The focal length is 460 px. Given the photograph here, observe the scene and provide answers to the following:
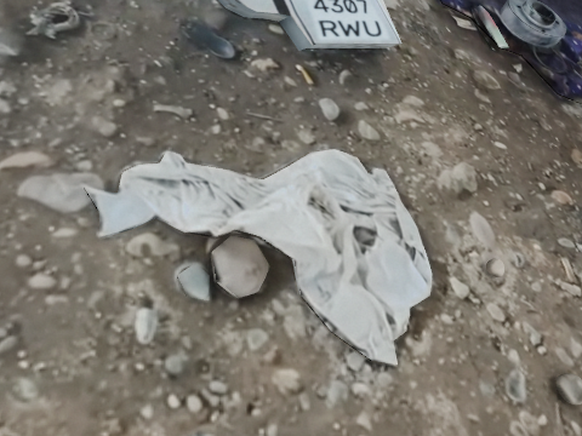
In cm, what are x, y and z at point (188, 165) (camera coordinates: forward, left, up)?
(49.4, 11.2, 5.7)

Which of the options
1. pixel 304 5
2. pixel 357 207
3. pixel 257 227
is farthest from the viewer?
pixel 304 5

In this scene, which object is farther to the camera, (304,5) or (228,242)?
(304,5)

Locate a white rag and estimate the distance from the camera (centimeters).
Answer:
[349, 268], 47.0 centimeters

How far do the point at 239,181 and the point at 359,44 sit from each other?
1.085ft

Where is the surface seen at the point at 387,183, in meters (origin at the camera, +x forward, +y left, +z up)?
(0.566, -0.119, 0.043)

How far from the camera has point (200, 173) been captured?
0.49 meters

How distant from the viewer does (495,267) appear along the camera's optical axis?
1.758ft

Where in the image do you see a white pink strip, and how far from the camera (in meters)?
[502, 42], 0.846 meters

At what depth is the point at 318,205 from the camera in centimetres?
50.7

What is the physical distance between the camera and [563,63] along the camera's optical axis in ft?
2.93

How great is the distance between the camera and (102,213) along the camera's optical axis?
1.421 feet

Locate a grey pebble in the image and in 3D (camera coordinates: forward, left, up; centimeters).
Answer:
[194, 274], at (42.0, 8.9, -5.2)

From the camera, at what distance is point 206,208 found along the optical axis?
0.46 meters

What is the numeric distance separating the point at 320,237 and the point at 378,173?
146mm

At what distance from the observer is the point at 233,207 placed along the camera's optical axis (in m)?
0.48

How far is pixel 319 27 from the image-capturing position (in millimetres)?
660

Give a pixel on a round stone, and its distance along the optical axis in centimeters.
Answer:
[227,260], 42.7 centimeters

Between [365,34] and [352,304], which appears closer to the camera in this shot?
[352,304]

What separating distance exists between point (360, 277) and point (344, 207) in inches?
3.36

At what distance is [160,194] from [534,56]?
787mm
